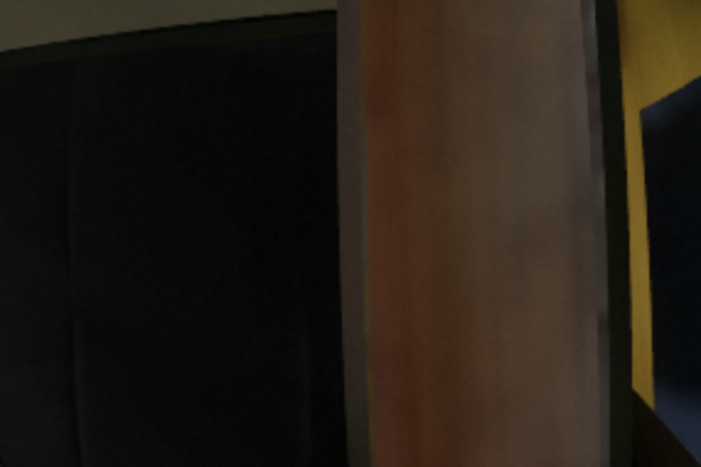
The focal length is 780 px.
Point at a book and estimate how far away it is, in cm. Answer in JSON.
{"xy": [539, 364], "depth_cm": 7.3}
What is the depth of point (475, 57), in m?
0.07
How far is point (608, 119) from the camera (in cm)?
7.1
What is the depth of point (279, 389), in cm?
106.8
